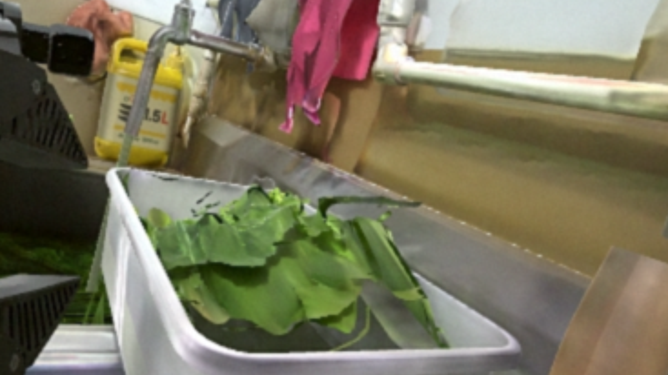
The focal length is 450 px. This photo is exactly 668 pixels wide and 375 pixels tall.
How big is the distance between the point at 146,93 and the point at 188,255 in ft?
1.206

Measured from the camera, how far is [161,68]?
816 mm

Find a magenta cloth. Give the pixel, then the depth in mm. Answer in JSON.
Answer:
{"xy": [334, 13], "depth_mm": 501}

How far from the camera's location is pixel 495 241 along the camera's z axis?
1.216ft

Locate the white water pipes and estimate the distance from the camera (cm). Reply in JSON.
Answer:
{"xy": [521, 86], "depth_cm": 34.5}

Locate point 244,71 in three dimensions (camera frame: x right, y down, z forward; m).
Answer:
(-0.180, -0.213, 0.813)

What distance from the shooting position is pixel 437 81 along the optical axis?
1.330 feet

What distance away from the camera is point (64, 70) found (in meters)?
0.456

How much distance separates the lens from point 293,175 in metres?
0.569

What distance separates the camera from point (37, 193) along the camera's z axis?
2.274 feet

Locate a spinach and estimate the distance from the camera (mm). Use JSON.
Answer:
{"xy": [279, 244], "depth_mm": 305}

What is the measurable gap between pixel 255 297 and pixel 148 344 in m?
0.066

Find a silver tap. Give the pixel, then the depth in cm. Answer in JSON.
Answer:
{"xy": [233, 48], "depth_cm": 60.3}

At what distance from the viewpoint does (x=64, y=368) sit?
26.3 cm

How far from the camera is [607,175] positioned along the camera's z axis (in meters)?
0.335

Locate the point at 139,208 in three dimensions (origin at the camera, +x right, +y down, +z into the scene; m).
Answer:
(-0.202, 0.021, 0.423)

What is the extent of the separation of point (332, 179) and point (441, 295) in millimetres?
221
